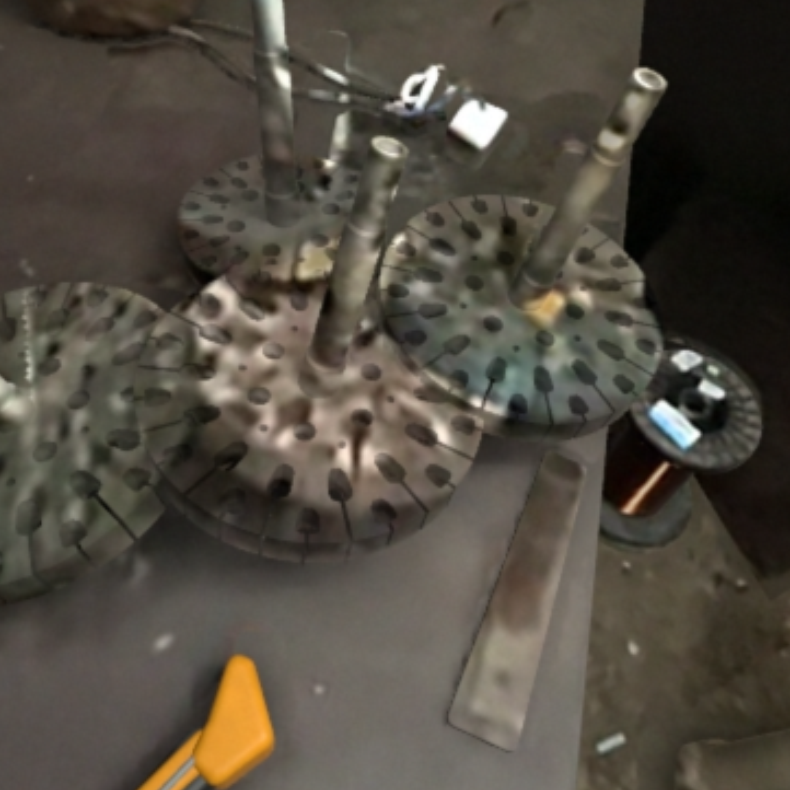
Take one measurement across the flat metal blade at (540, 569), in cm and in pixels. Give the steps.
Actual size ≈ 11.5 cm
Edges: (478, 739), (580, 464)
Size in pixels = √((580 - 478)² + (739 - 464)²) = 293 px
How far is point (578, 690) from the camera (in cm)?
27.4
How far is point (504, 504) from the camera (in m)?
0.31
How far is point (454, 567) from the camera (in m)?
0.29
